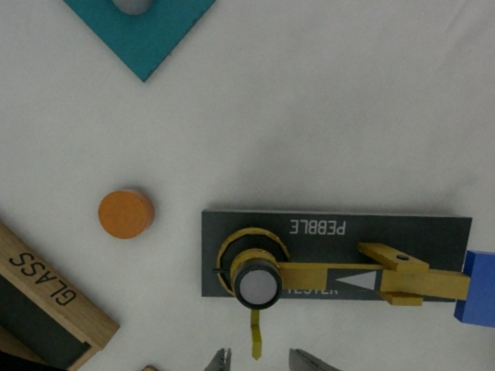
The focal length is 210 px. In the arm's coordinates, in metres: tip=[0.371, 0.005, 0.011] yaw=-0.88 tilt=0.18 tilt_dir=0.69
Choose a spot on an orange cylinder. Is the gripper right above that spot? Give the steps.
Orange cylinder: at (126, 215)
Spot straight below the gripper: (258, 314)
Error right in the picture ≈ -0.093 m
Error up in the picture ≈ 0.052 m
Picture right, in the arm's axes = (cos(yaw), sin(yaw)) = (cos(-0.88), sin(-0.88)) = (0.637, -0.771)
Picture up, in the arm's axes = (-sin(yaw), cos(yaw)) = (0.771, 0.637)
Move = error right × picture right + error up × picture up = -0.093 × (0.637, -0.771) + 0.052 × (0.771, 0.637) = (-0.019, 0.105) m
Goal = tip + move = (0.371, 0.005) + (-0.019, 0.105) = (0.352, 0.110) m
Distance to move = √((-0.019)² + 0.105²) = 0.107 m
Lined up (within 0.02 m)? 0.107 ≥ 0.02, so no
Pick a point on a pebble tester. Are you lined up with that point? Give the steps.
Pebble tester: at (351, 246)
Spot straight below the gripper: (258, 314)
Error right in the picture ≈ 0.073 m
Error up in the picture ≈ 0.029 m
Picture right, in the arm's axes = (cos(yaw), sin(yaw)) = (cos(-0.88), sin(-0.88)) = (0.637, -0.771)
Picture up, in the arm's axes = (-sin(yaw), cos(yaw)) = (0.771, 0.637)
Move = error right × picture right + error up × picture up = 0.073 × (0.637, -0.771) + 0.029 × (0.771, 0.637) = (0.069, -0.038) m
Goal = tip + move = (0.371, 0.005) + (0.069, -0.038) = (0.440, -0.033) m
Distance to move = √(0.069² + (-0.038)²) = 0.079 m
Lined up (within 0.02 m)? 0.079 ≥ 0.02, so no
